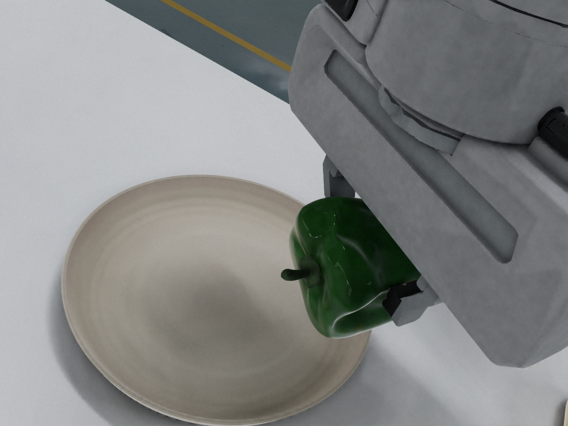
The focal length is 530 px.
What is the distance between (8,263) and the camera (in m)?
0.379

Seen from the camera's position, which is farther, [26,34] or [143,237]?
[26,34]

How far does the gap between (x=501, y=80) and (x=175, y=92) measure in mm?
471

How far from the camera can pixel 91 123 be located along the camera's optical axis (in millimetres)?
519

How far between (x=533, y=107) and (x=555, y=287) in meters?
0.064

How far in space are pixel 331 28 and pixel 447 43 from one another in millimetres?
90

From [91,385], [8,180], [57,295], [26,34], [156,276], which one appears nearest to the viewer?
[91,385]

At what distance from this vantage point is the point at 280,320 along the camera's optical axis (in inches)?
15.73

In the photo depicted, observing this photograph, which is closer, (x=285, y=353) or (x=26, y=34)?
(x=285, y=353)

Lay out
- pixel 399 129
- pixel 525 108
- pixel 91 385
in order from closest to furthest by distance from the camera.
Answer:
pixel 525 108 → pixel 399 129 → pixel 91 385

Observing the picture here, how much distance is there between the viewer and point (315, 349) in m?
0.388

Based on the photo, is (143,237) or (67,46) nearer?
(143,237)

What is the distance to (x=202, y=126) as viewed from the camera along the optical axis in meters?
0.564

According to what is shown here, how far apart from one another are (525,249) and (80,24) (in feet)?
2.044

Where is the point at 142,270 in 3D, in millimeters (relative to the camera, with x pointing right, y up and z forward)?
(-107, -43, 399)

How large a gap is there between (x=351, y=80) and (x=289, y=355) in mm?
205

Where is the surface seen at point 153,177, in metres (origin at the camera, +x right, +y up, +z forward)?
(-0.120, 0.033, 0.486)

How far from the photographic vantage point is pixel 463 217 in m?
0.219

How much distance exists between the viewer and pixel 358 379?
0.387m

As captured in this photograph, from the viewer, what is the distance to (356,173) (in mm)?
273

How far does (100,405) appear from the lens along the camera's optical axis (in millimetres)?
324

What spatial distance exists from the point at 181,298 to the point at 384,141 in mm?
210

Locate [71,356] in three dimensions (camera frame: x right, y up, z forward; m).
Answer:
(-0.138, -0.093, 0.342)
